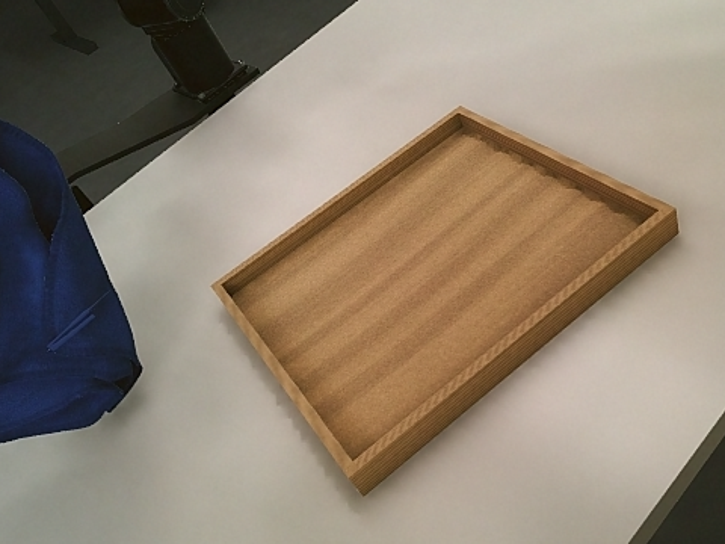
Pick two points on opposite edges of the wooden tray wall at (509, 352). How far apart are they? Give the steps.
Actual size ≈ 28.9 cm
Edges: (353, 483), (676, 213)
Size in pixels = √((676 − 353)² + (483 − 213)²) = 421 px
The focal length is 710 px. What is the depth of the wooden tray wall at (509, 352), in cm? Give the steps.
Depth = focal length × actual size ÷ size in pixels = 710 × 28.9 ÷ 421 = 48.7 cm
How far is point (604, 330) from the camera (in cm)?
48.1
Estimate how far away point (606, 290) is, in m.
0.50
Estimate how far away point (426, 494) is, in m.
0.44
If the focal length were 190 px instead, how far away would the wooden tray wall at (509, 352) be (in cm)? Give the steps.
Depth = focal length × actual size ÷ size in pixels = 190 × 28.9 ÷ 421 = 13.0 cm
